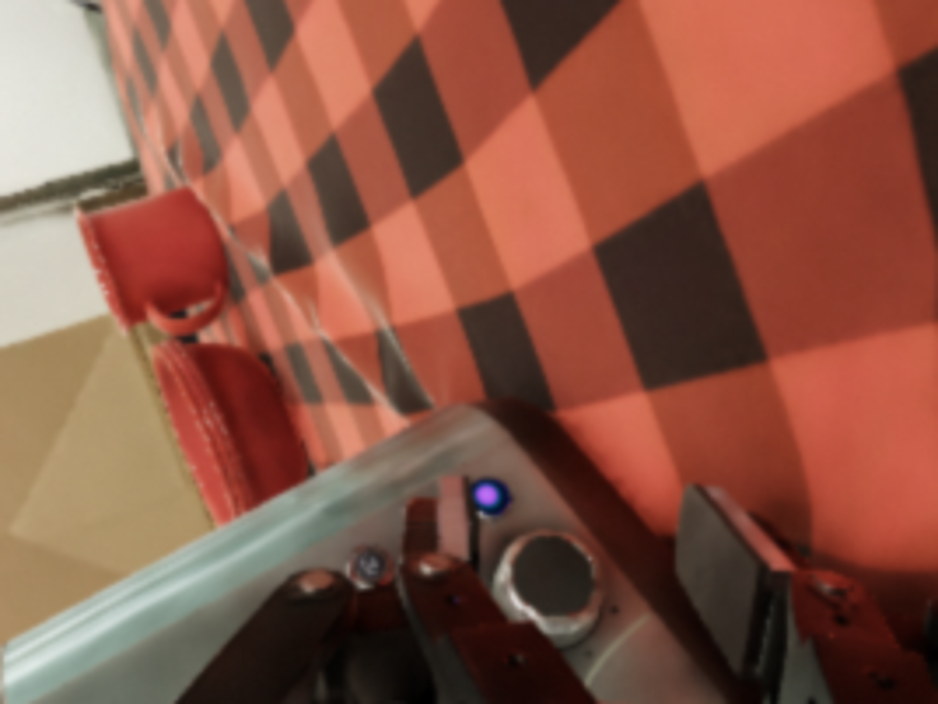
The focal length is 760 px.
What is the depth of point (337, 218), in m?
0.323
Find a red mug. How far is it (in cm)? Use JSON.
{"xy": [141, 264], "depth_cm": 49.8}
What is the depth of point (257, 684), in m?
0.092
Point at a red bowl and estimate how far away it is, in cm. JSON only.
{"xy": [246, 390], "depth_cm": 49.1}
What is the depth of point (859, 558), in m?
0.139
